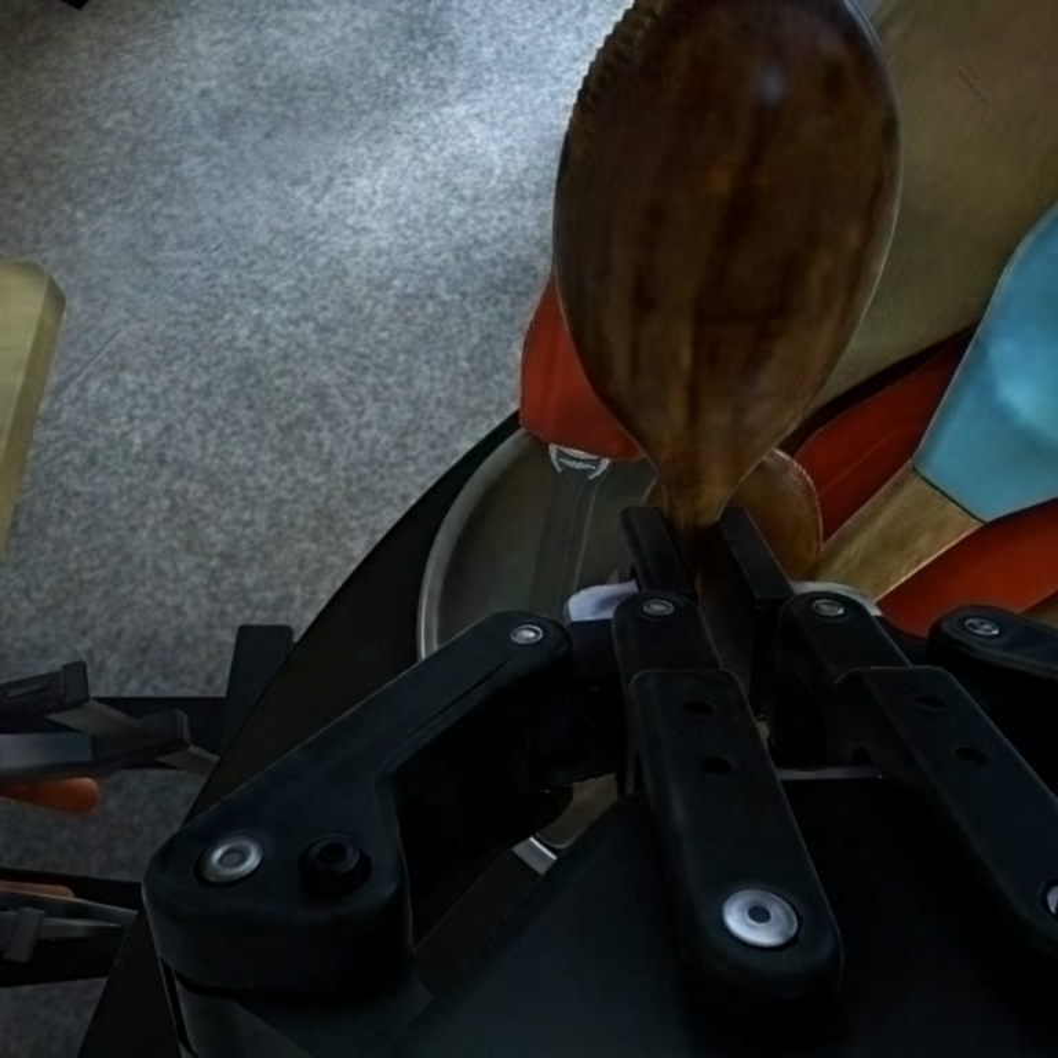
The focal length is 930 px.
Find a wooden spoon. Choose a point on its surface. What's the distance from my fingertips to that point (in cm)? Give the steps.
Where the fingertips would meet: pixel (681, 559), depth ≈ 17.0 cm
Wooden spoon: pixel (768, 142), depth ≈ 10.0 cm
Forward = object depth − fingertip depth = 10.0 − 17.0 = -7.0 cm
Right of the fingertips ≈ -0.2 cm
Down from the fingertips ≈ -4.7 cm
Total distance = √(forward² + right² + down²) = √((-7.0)² + (-0.2)² + (-4.7)²) = 8.4 cm
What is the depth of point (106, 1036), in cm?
34.3
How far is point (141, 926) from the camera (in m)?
0.358
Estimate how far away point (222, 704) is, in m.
1.072
